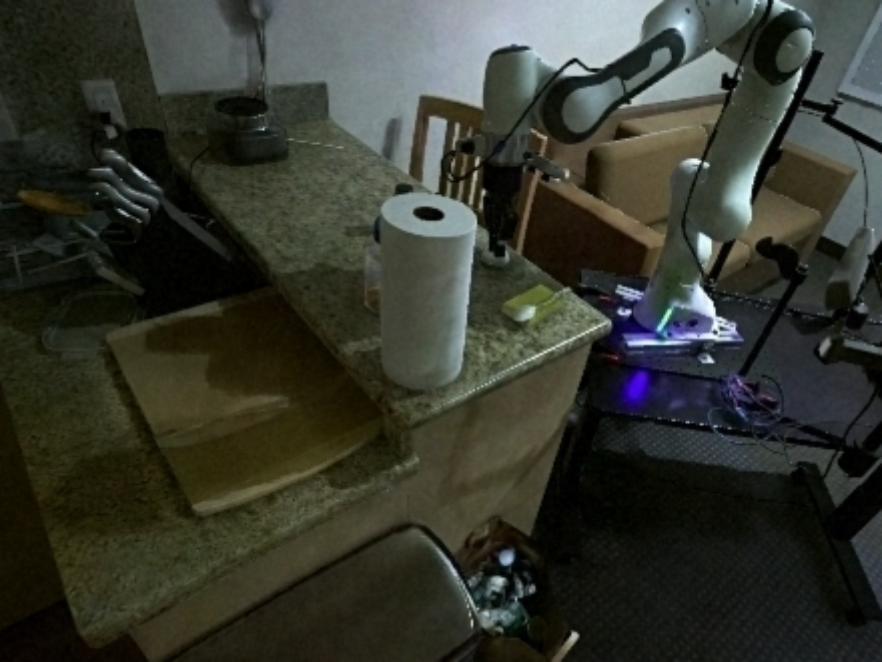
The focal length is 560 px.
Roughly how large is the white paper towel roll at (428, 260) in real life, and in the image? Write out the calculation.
True size ≈ 30.2 cm
Endpoints: (428, 192), (428, 388)
Size in the image = 388 - 192 = 196 px
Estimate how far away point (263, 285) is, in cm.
122.9
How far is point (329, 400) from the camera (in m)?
0.991
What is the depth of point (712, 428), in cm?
126.5
